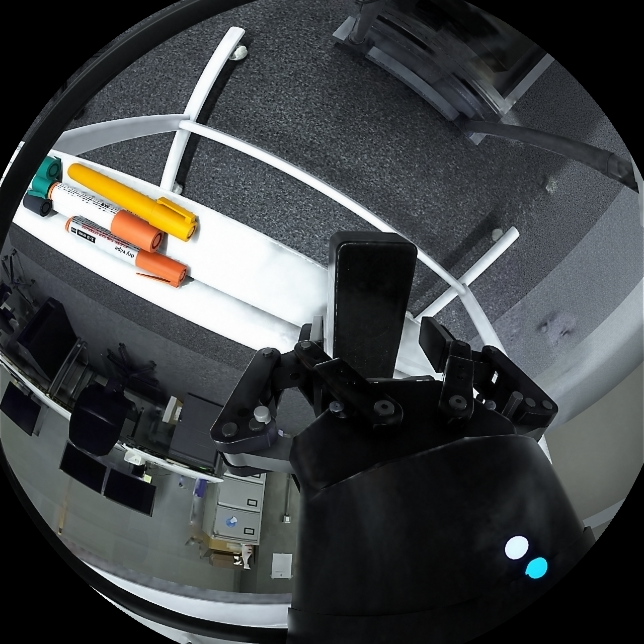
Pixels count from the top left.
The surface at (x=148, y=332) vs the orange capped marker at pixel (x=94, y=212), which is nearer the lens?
the orange capped marker at pixel (x=94, y=212)
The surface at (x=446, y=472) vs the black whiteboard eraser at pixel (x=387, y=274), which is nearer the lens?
the surface at (x=446, y=472)
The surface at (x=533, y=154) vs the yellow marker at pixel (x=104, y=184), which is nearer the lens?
the yellow marker at pixel (x=104, y=184)
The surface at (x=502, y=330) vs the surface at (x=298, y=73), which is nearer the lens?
the surface at (x=298, y=73)
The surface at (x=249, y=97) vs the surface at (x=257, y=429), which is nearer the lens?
the surface at (x=257, y=429)
